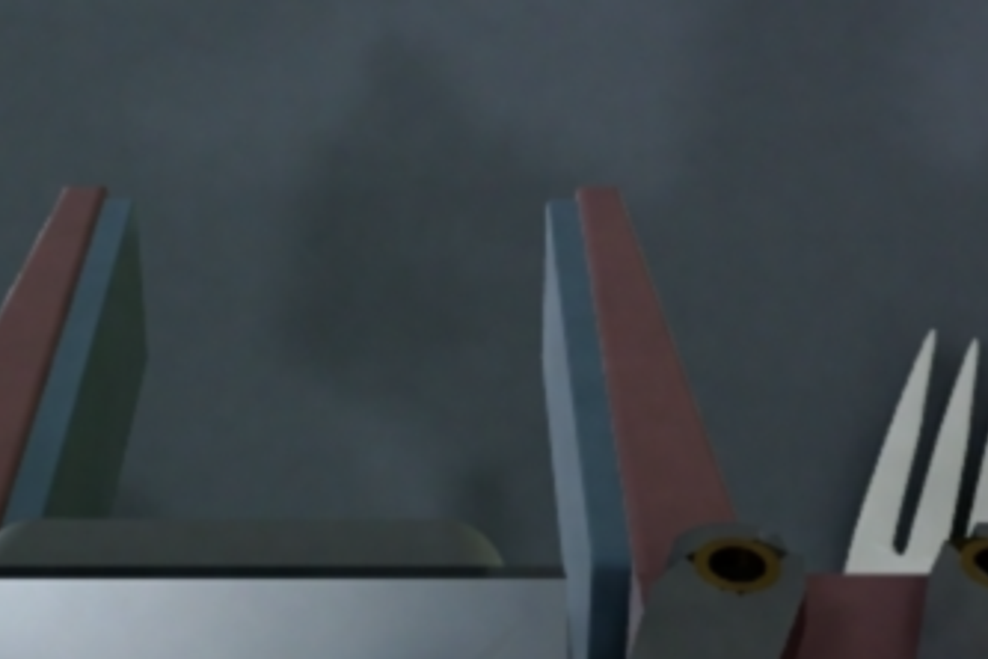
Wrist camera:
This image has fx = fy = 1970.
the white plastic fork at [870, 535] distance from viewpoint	266 millimeters
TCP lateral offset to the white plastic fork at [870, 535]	Right 69 millimeters
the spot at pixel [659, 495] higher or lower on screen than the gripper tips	Lower
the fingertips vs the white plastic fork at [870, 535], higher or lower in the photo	Higher
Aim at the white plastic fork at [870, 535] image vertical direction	Down
